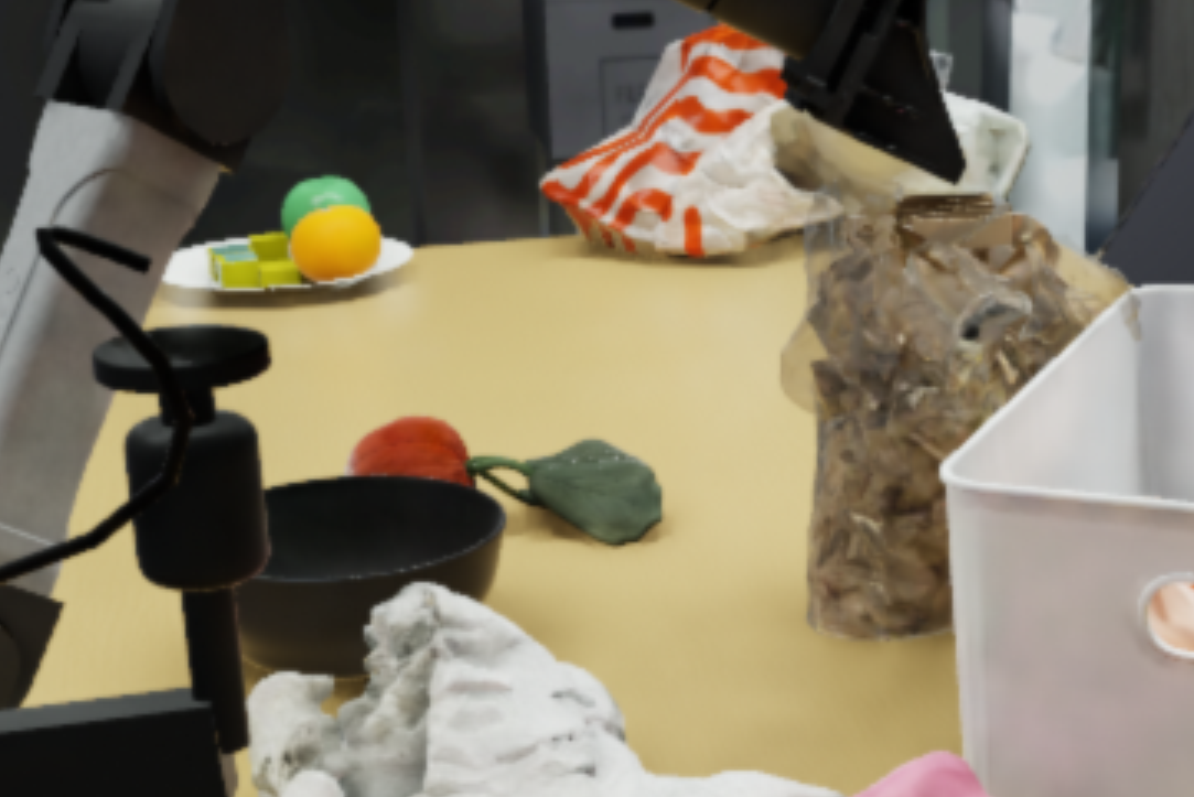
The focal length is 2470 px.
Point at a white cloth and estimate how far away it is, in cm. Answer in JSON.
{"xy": [458, 702], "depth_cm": 105.5}
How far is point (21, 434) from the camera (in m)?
1.001
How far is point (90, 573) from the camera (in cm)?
144.1
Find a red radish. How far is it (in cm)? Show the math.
Position in the image: (597, 477)
Opposite edges: (371, 429), (661, 508)
Size in pixels = √((661 − 371)² + (508 − 429)²) = 301 px
Real size ≈ 17.8 cm
Depth = focal length × real size ÷ size in pixels = 2470 × 17.8 ÷ 301 = 146.1 cm
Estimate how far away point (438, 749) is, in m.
1.047
